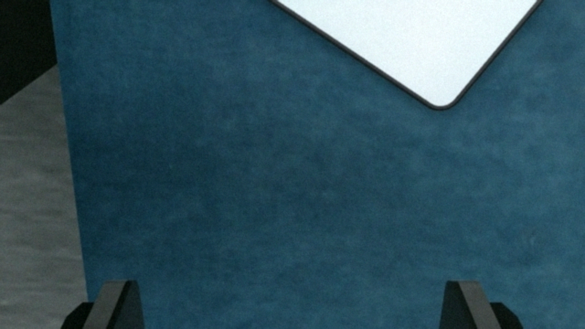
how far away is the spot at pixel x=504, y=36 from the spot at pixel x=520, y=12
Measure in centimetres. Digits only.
1.5
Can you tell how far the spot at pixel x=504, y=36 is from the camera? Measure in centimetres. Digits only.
33.4
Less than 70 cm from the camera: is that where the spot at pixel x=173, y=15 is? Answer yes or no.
yes
